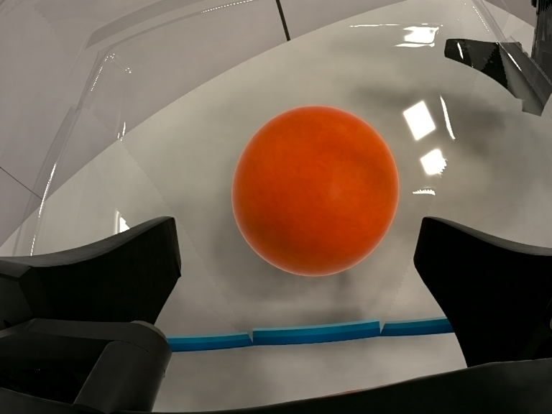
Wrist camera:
How much farther away does the spot at (520, 21) sit than the spot at (297, 136)? (in m)
Close to 0.152 m.

Which has the lower depth value, the orange fruit seen at (292, 199) or the spot at (179, 339)?
The orange fruit seen at (292, 199) is nearer the lens.

Give me the range from the camera to the spot at (475, 336). (in m)
0.063 m or so.

What's the camera depth reading for the spot at (162, 303)? (in m)
Close to 0.088 m.

